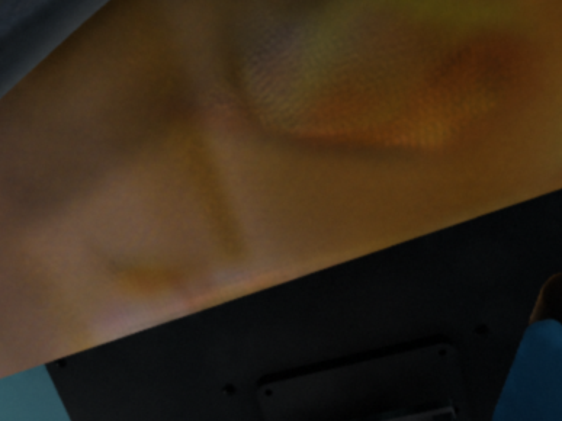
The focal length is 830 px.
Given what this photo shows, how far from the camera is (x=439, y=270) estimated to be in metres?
0.68

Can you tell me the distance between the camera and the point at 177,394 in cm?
71.8

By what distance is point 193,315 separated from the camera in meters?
0.69

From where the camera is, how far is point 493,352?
2.330 ft

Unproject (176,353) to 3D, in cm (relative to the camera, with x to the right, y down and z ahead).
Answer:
(-9.0, 12.3, 70.3)

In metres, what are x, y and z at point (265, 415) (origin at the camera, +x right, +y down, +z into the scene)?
(-0.014, 0.178, 0.711)

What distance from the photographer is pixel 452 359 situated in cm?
69.4

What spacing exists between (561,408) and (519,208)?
0.57 m

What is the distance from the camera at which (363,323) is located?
0.70m

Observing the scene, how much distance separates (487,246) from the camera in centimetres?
67.4

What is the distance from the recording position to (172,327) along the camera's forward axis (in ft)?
2.27

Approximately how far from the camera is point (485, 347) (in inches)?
27.89

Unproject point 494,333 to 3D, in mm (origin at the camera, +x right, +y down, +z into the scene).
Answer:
(176, 103, 703)
